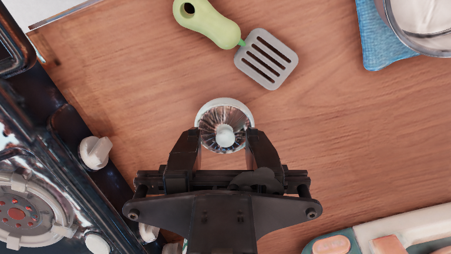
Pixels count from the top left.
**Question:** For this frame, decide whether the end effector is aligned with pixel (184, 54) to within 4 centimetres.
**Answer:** No

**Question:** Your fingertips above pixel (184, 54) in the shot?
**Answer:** No

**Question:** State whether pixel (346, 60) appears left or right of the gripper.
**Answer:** Right

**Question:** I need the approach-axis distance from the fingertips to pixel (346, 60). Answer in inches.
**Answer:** About 1.3 inches

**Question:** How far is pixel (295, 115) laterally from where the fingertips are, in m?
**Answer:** Right: 0.058 metres

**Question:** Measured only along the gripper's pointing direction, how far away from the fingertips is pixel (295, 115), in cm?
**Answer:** About 3.5 centimetres

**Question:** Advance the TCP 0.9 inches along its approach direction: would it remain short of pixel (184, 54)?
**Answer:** Yes

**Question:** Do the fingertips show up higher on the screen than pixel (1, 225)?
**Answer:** Yes

